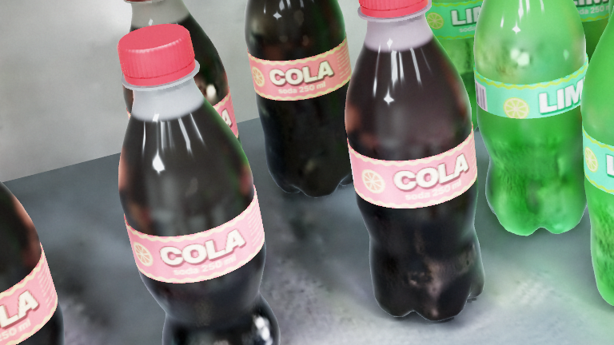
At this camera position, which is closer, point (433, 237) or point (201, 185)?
point (201, 185)

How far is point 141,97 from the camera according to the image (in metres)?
0.452

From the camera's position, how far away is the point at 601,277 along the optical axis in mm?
514

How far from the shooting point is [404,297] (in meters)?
0.525

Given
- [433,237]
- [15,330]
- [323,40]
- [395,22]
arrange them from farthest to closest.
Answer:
[323,40]
[433,237]
[395,22]
[15,330]

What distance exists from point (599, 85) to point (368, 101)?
9.7cm

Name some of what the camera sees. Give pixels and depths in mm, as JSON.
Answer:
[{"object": "dark soda bottle", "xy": [177, 226], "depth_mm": 458}]

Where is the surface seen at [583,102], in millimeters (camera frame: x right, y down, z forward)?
(118, -30, 483)

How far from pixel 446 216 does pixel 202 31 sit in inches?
6.27

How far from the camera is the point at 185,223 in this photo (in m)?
0.457

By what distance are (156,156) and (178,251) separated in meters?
0.041

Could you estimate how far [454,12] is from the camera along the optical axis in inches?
25.76

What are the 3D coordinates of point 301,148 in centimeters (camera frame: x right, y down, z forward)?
(-0.3, -1.3, 63.4)

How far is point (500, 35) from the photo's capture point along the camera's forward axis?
1.751 feet

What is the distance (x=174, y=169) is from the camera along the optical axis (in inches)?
17.77

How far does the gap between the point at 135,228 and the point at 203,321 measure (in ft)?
0.171

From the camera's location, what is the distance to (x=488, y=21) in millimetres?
539

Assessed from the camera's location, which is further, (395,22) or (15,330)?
(395,22)
